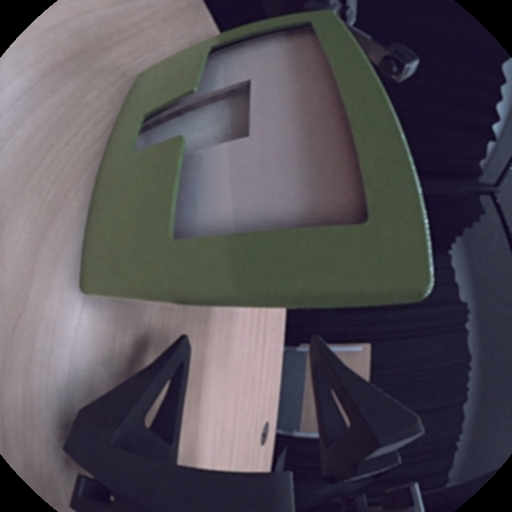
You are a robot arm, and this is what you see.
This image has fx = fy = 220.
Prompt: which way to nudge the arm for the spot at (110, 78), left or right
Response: Left.

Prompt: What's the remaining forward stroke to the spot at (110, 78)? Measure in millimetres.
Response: 39 millimetres.

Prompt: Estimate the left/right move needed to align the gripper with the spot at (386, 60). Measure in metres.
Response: 0.109 metres right.

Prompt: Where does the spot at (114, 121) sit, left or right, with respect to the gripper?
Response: Left.

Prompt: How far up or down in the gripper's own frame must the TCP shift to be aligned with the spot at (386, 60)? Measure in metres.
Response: 0.188 metres up.

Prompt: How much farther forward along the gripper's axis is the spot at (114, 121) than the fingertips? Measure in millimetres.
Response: 36 millimetres.

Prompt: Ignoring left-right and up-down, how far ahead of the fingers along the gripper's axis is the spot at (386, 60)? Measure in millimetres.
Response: 88 millimetres.

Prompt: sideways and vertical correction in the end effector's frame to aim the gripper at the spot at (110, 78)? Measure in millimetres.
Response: 82 millimetres left and 154 millimetres up.

